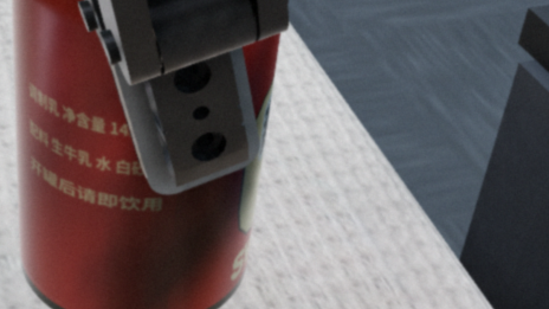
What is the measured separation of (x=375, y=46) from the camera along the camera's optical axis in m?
1.88

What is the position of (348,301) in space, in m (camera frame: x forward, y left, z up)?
(0.361, -0.025, -0.049)

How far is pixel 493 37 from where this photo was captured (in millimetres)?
1959

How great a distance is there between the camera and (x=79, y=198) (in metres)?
0.21

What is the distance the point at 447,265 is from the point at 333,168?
63mm

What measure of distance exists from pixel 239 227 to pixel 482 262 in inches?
13.79

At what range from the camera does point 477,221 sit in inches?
21.94

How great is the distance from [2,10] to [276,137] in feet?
0.47

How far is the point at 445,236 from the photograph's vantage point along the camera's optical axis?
1500 mm

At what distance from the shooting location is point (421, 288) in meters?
0.37

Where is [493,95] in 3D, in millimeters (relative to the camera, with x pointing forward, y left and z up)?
(1803, -373, 100)

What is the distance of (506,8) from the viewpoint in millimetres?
2052

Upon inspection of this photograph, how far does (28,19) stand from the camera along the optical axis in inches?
7.74

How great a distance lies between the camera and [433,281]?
1.226 ft

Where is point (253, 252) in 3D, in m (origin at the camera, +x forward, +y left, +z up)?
(0.375, 0.007, -0.034)
